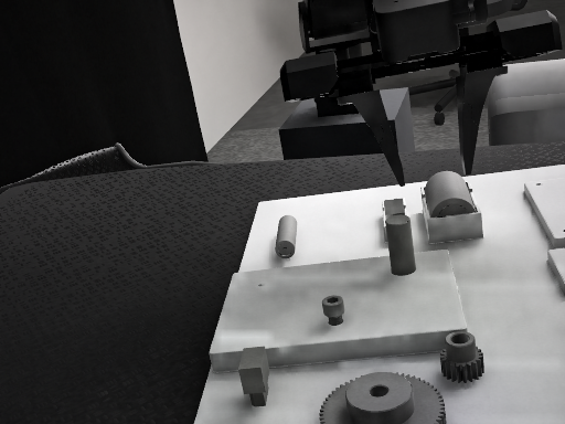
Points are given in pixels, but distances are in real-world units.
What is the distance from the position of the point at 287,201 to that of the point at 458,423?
1.143 ft

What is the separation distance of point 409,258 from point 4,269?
365mm

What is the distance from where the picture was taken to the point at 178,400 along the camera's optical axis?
0.47 metres

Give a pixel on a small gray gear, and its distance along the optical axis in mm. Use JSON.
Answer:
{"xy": [458, 363], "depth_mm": 427}

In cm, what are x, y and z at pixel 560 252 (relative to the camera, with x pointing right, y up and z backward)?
(18.2, -2.6, -52.8)

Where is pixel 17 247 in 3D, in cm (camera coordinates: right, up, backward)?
(-24.3, -3.3, -73.5)

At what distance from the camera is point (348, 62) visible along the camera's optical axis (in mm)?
563

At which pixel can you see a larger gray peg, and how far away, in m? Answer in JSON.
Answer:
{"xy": [404, 239], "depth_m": 0.514}

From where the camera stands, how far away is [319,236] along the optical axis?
0.64 metres

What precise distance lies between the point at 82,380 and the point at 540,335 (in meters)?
0.28

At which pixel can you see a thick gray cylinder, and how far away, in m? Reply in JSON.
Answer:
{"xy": [450, 193], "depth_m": 0.585}

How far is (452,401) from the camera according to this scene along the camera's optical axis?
41.5cm

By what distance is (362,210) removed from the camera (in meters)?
0.67

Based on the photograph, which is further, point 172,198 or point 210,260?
point 172,198

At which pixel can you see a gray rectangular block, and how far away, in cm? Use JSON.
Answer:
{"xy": [258, 364], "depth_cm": 42.9}

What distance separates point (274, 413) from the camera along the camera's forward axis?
431 millimetres

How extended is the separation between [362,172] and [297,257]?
7.67 inches

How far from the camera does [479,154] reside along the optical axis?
30.29 inches

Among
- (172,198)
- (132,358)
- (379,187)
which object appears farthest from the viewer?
(172,198)

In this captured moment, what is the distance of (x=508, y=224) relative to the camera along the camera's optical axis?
1.964ft

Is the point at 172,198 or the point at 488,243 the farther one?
the point at 172,198
